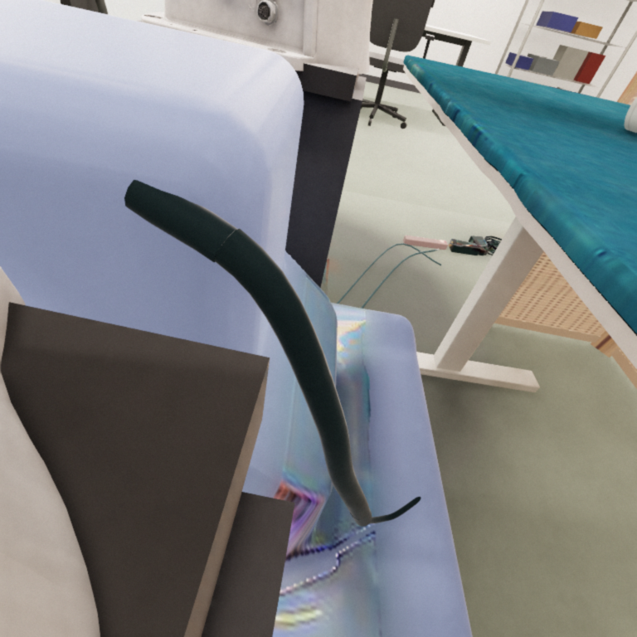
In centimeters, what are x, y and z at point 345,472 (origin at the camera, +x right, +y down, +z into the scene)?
(1.5, 8.8, 20.5)

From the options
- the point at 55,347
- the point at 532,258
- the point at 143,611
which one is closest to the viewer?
the point at 143,611

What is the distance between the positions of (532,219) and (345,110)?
8.11 inches

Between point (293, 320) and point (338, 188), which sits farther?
point (338, 188)

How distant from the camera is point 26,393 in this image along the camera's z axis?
0.050m

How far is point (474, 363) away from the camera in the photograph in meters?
1.143

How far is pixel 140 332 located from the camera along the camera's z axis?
6.2 centimetres

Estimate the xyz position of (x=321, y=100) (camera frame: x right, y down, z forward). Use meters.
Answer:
(0.003, -0.205, 0.337)

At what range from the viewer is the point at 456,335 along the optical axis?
1.002 metres

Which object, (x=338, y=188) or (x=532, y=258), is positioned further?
(x=532, y=258)

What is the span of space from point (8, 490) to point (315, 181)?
0.392m

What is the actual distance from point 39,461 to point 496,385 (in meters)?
1.243

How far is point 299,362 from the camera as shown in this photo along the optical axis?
149 millimetres

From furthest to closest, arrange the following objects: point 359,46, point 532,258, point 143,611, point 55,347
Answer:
1. point 532,258
2. point 359,46
3. point 55,347
4. point 143,611

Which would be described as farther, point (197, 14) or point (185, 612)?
point (197, 14)

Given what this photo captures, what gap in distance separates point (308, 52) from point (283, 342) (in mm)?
292

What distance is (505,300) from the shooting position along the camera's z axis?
0.911 metres

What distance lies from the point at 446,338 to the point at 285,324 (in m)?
1.000

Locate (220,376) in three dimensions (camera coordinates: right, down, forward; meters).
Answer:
(-0.016, 0.009, 0.058)

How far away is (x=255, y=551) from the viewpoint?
0.058 metres

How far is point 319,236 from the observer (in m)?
0.431

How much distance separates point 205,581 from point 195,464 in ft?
0.043

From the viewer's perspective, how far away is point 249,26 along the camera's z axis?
1.031ft
